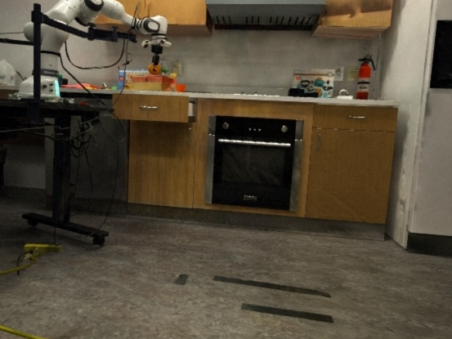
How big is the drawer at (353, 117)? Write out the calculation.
True size: about 49.4 cm
Endpoints: (313, 116), (397, 119)
Apparent size = sqrt((397 - 313)^2 + (119 - 116)^2) = 84 px
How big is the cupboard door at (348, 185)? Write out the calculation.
True size: about 57.2 cm
Endpoints: (346, 220), (353, 130)
Apparent size = sqrt((353 - 346)^2 + (220 - 130)^2) = 90 px
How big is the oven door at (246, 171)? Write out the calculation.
True size: about 59.9 cm
Endpoints: (205, 168), (299, 175)
Apparent size = sqrt((299 - 205)^2 + (175 - 168)^2) = 94 px
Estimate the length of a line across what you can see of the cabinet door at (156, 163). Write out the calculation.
True size: about 45.0 cm
Endpoints: (129, 162), (194, 165)
Apparent size = sqrt((194 - 129)^2 + (165 - 162)^2) = 65 px
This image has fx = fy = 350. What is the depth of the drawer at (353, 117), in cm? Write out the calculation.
Distance from the camera = focal length * true size / apparent size = 350 * 49.4 / 84 = 205.8 cm
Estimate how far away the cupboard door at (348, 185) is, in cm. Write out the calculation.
Distance from the camera = focal length * true size / apparent size = 350 * 57.2 / 90 = 222.4 cm
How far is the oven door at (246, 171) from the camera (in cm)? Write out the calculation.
Distance from the camera = focal length * true size / apparent size = 350 * 59.9 / 94 = 223.0 cm
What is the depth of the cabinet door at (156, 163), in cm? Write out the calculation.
Distance from the camera = focal length * true size / apparent size = 350 * 45.0 / 65 = 242.3 cm
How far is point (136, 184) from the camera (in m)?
2.403
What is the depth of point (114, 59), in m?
2.964
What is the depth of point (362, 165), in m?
2.180
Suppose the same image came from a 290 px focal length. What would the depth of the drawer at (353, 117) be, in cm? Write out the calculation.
Distance from the camera = focal length * true size / apparent size = 290 * 49.4 / 84 = 170.5 cm
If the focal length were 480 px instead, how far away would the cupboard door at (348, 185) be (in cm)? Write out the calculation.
Distance from the camera = focal length * true size / apparent size = 480 * 57.2 / 90 = 305.1 cm
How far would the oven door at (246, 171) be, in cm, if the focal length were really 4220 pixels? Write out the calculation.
Distance from the camera = focal length * true size / apparent size = 4220 * 59.9 / 94 = 2689.1 cm
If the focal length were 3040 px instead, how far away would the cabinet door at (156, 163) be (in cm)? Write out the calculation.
Distance from the camera = focal length * true size / apparent size = 3040 * 45.0 / 65 = 2104.6 cm
